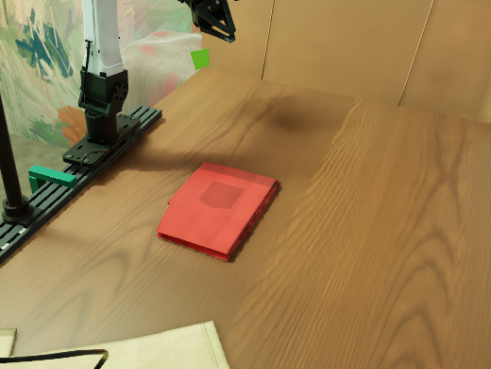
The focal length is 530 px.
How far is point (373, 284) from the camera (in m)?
0.83
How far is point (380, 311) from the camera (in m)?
0.79
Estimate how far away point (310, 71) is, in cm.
140.9
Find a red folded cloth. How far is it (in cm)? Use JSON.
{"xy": [196, 208], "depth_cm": 95.1}
